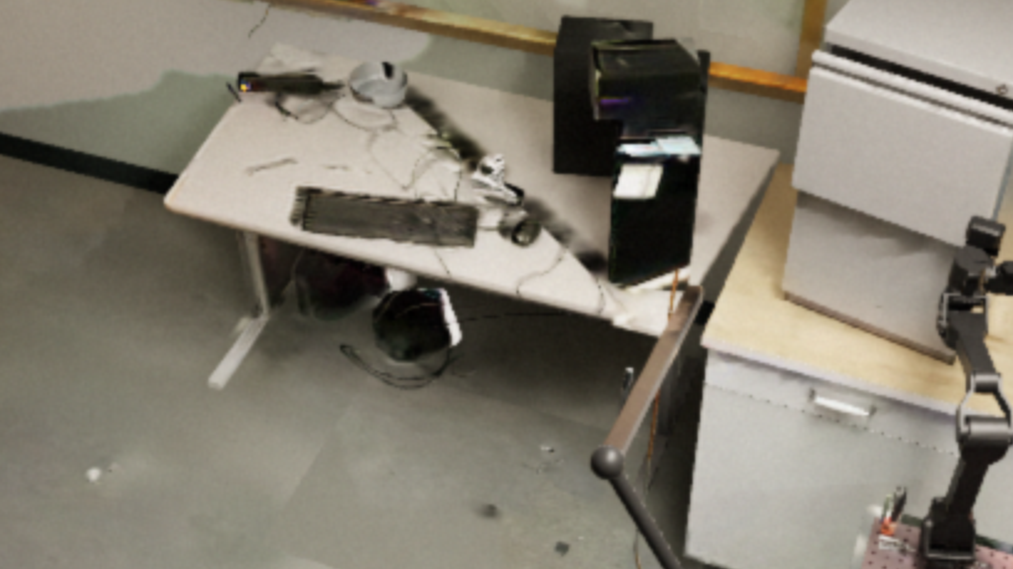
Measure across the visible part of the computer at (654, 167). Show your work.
Real size ≈ 18.5 cm
Opposite edges: (613, 164), (699, 171)
Size in the image = √((699 − 613)² + (171 − 164)²) = 86 px
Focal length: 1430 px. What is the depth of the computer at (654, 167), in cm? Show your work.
Distance = focal length × real size ÷ size in the image = 1430 × 18.5 ÷ 86 = 307.6 cm
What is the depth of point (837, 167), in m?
2.69
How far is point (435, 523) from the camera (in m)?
3.78
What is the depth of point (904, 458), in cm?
302.2
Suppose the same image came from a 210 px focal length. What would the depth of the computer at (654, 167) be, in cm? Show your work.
Distance = focal length × real size ÷ size in the image = 210 × 18.5 ÷ 86 = 45.2 cm
